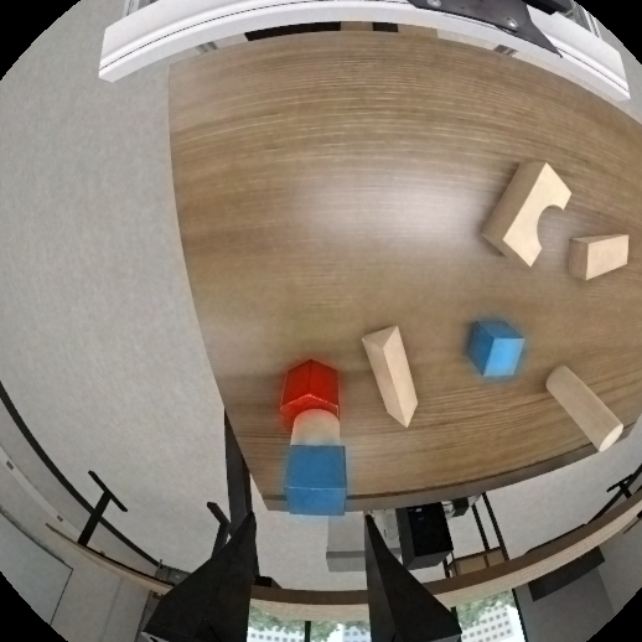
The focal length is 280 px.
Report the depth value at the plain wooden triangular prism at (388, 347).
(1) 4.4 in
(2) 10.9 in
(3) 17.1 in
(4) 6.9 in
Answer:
4
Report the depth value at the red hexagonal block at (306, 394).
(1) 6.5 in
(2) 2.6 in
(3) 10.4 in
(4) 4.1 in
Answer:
1
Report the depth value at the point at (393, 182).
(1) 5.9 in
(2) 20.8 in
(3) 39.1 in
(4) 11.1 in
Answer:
1
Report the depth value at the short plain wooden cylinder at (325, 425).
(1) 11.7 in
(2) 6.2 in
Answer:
2
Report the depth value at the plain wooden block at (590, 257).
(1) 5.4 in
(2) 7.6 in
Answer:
1
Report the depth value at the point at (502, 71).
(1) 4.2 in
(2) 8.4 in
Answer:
1
